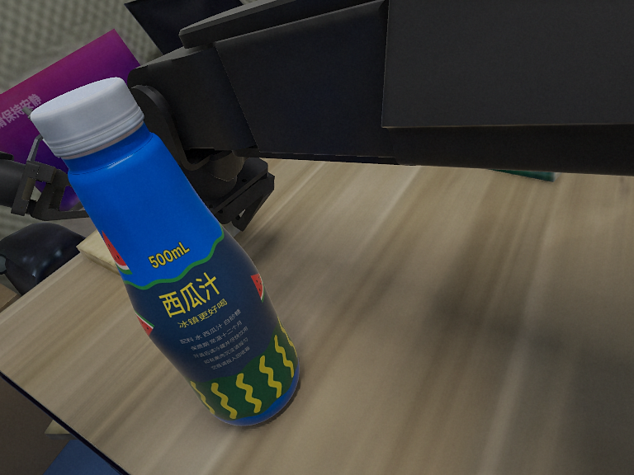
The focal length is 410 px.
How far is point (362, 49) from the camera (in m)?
0.156
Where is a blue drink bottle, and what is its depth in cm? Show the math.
Position in the image: (238, 350)
Opposite edges: (129, 297), (236, 242)
Span in the image = sqrt((236 - 129)^2 + (297 - 242)^2) = 120 px
Real span ≈ 6.2 cm
Depth = focal length * real span / span in the image = 410 * 6.2 / 120 = 21.2 cm
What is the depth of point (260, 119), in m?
0.219
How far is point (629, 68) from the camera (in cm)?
9.7
